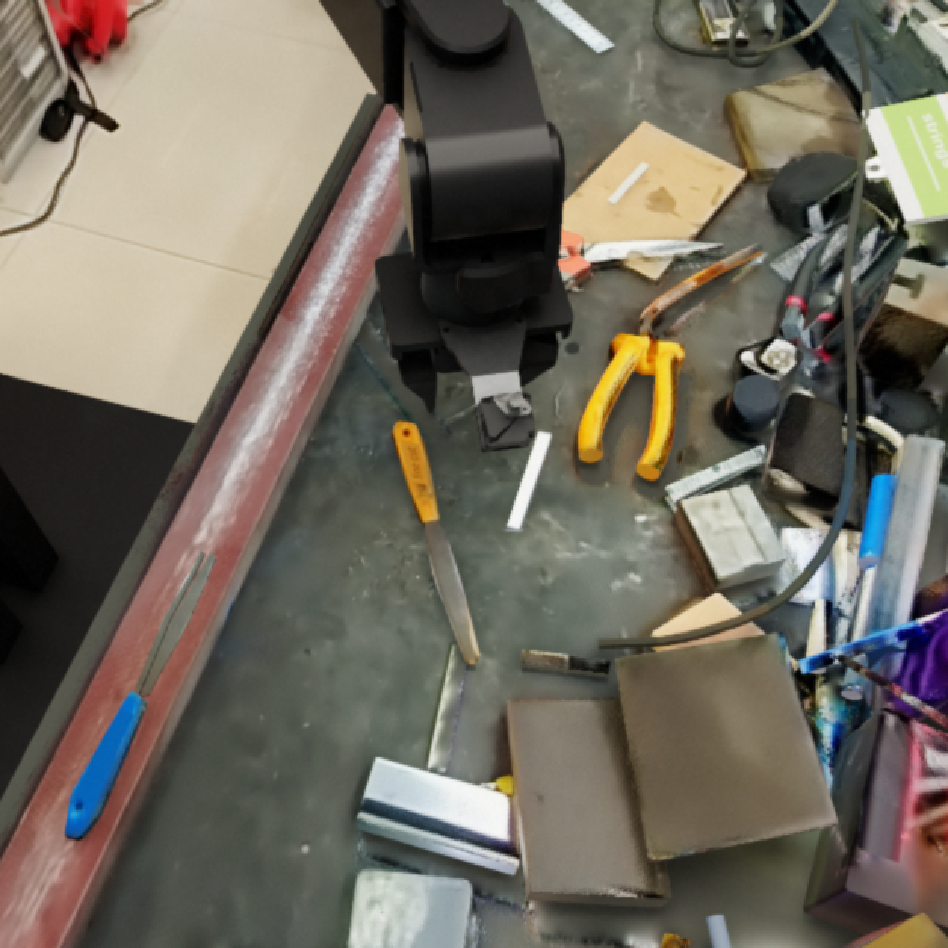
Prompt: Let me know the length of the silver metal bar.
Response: Looks like 89 mm.

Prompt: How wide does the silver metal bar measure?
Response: Probably around 42 mm.

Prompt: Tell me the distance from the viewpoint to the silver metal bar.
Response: Maybe 569 mm.

